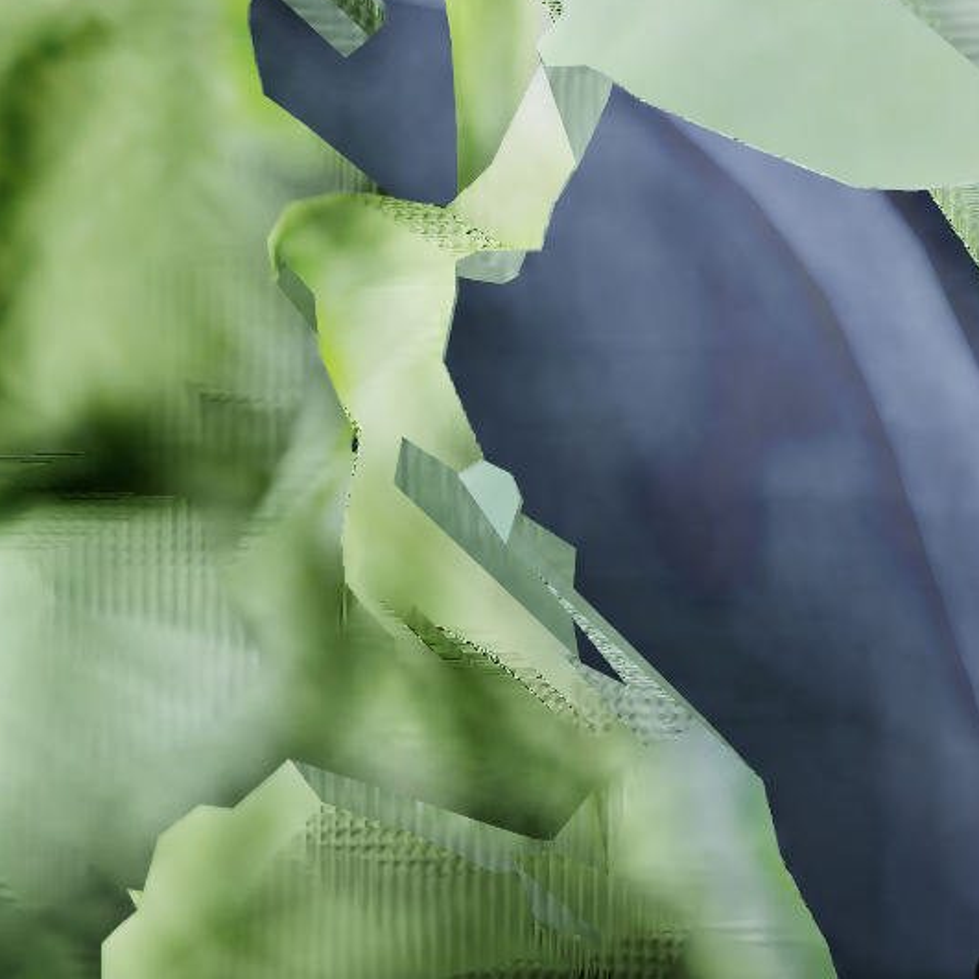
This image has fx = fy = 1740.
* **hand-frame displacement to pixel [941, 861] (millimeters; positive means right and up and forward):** (+41, -15, +36)
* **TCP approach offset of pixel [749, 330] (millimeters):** 52
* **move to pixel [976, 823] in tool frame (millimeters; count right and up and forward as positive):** (+44, -11, +37)
